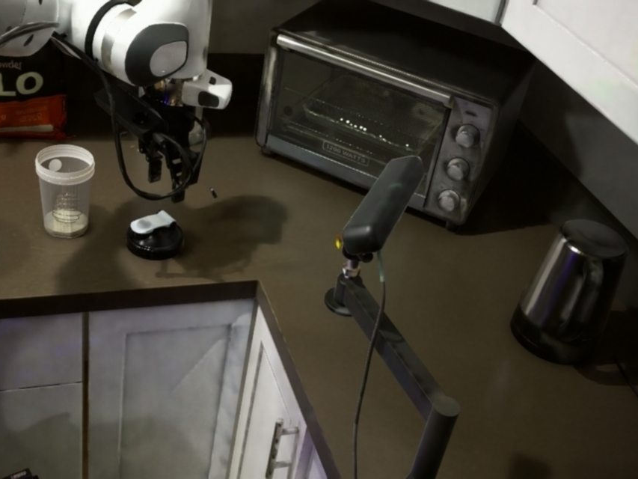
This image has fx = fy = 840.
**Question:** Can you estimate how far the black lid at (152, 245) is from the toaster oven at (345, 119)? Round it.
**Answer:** Around 44 cm.

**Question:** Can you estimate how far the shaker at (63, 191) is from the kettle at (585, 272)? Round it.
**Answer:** Around 80 cm.

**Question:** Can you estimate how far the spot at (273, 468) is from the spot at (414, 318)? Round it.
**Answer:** Around 33 cm.

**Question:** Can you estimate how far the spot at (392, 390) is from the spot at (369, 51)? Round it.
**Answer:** Around 63 cm.

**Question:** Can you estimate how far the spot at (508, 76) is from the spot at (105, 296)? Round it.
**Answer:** Around 81 cm.

